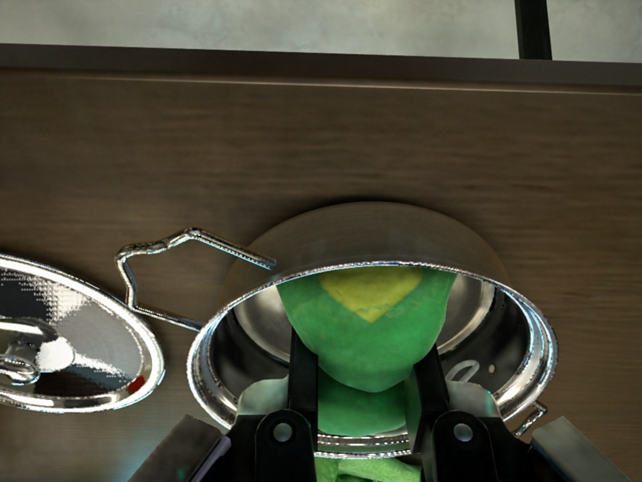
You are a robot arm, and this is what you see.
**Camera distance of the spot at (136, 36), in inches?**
Around 30.3 inches.

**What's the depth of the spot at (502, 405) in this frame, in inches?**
Approximately 5.6 inches.

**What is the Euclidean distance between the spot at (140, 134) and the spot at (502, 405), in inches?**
Somewhere around 5.1 inches.

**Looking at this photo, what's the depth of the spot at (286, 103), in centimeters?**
Looks like 10.1 centimeters.

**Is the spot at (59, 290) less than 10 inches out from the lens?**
Yes

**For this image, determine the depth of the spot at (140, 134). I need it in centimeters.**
I'd say 10.6 centimeters.

